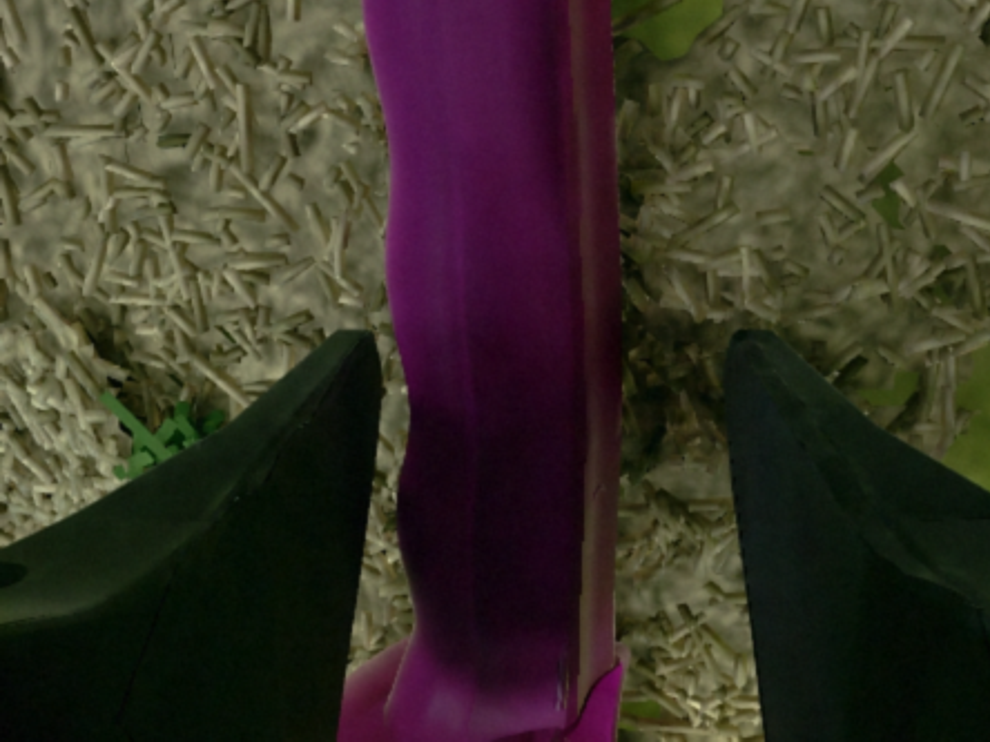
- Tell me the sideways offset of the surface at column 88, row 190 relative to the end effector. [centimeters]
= left by 6.5
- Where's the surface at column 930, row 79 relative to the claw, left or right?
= right
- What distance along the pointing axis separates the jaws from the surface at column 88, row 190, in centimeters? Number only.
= 2.5
